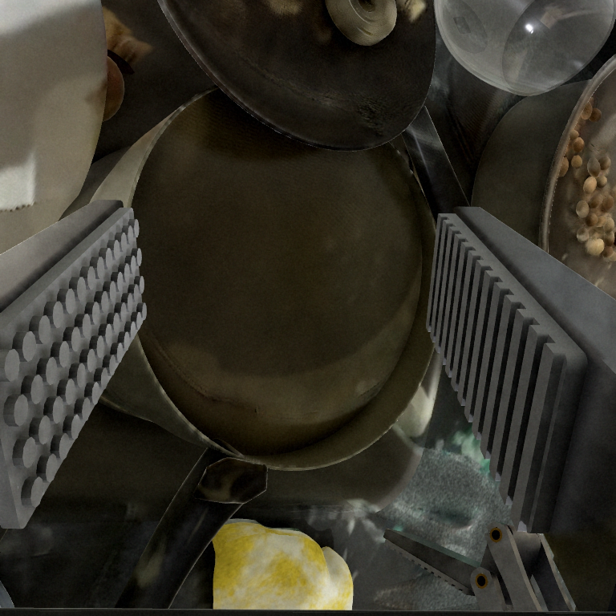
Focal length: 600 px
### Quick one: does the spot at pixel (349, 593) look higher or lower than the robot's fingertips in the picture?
The spot at pixel (349, 593) is lower in the picture.

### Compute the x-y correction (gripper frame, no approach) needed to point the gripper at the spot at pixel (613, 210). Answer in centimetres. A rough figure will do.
Move the gripper 21cm right and 6cm down.

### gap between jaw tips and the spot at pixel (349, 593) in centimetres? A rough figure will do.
32cm, roughly.

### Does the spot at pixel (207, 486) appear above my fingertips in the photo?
No.

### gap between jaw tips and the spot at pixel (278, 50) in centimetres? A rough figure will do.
22cm, roughly.

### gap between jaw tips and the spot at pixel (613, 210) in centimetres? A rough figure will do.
36cm, roughly.

